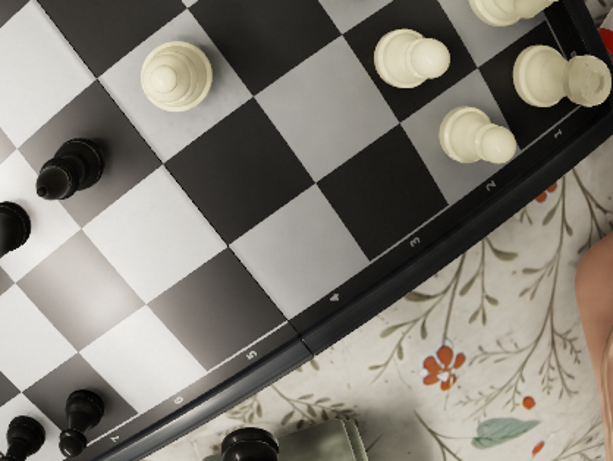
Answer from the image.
(1) What's the depth of the surface at (540, 242) in this frame?
Solution: Roughly 7.0 inches.
(2) What's the depth of the surface at (575, 112) in this frame?
Solution: Roughly 5.6 inches.
(3) What's the depth of the surface at (282, 168) in this frame?
Solution: Roughly 5.3 inches.
(4) What's the depth of the surface at (257, 361) in this frame?
Solution: Roughly 5.9 inches.
(5) What's the depth of the surface at (593, 78) in this frame?
Solution: Roughly 4.5 inches.
(6) What's the depth of the surface at (506, 131) in this frame?
Solution: Roughly 4.6 inches.
